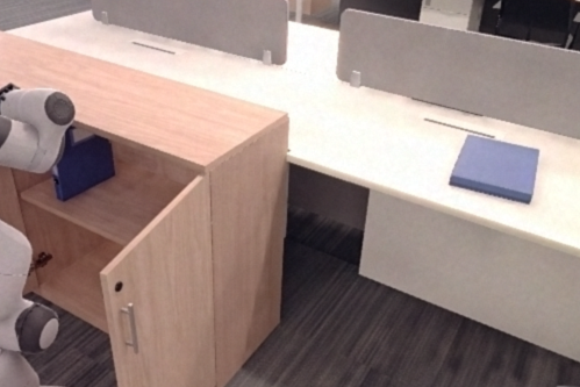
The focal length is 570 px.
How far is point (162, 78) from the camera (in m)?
1.964
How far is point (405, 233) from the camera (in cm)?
224.6
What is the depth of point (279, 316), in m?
2.199
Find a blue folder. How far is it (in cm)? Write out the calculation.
Pixel: (482, 173)
Edges: (458, 158), (535, 177)
Span in pixels = √((535 − 458)² + (177 − 158)²) = 79 px
Physical span ≈ 23.1 cm
Distance from the camera = focal length × physical span ÷ span in pixels = 570 × 23.1 ÷ 79 = 166.7 cm
